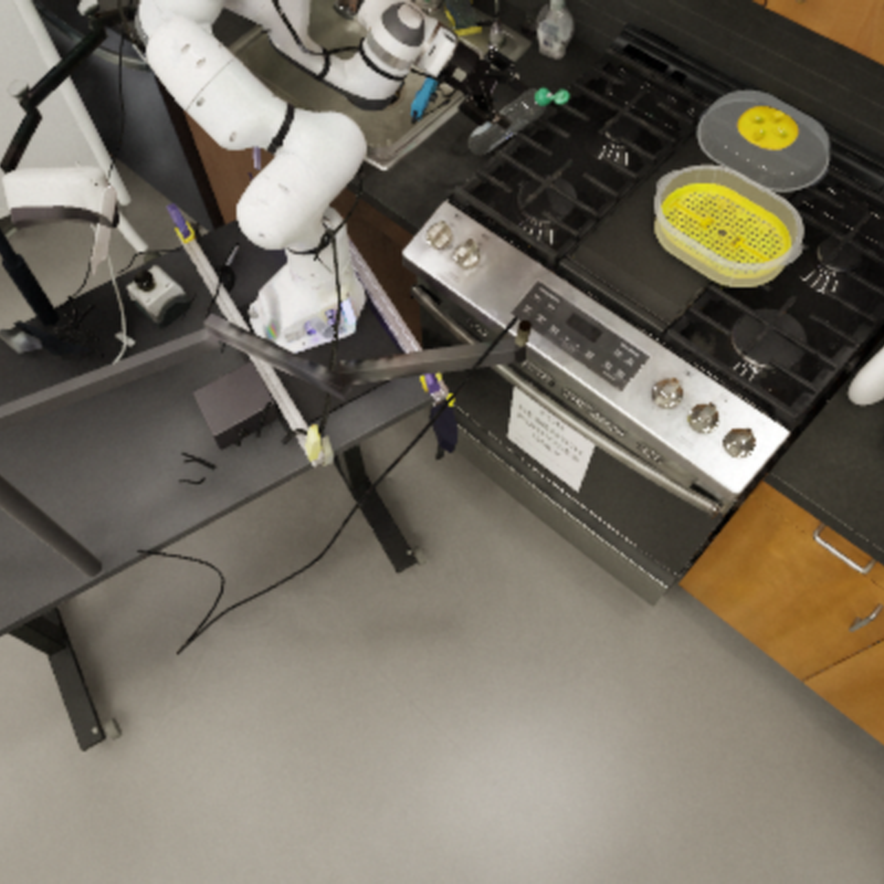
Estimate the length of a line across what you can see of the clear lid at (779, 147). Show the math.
Physical size ≈ 24.9 cm
Endpoints: (705, 108), (827, 172)
Apparent size = sqrt((827 - 705)^2 + (172 - 108)^2) = 138 px
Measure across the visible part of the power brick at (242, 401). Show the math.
Physical size ≈ 12.2 cm
Endpoints: (205, 421), (267, 389)
Apparent size = sqrt((267 - 205)^2 + (421 - 389)^2) = 70 px
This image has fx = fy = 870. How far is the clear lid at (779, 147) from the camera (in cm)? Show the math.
Distance from the camera = focal length * physical size / apparent size = 870 * 24.9 / 138 = 157.0 cm
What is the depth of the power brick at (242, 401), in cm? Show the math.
Distance from the camera = focal length * physical size / apparent size = 870 * 12.2 / 70 = 151.6 cm
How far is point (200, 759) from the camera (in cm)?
218.5
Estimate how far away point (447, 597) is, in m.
2.305
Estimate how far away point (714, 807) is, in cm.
203.4
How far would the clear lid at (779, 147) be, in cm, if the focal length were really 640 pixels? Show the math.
Distance from the camera = focal length * physical size / apparent size = 640 * 24.9 / 138 = 115.5 cm
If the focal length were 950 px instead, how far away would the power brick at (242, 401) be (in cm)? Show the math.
Distance from the camera = focal length * physical size / apparent size = 950 * 12.2 / 70 = 165.6 cm
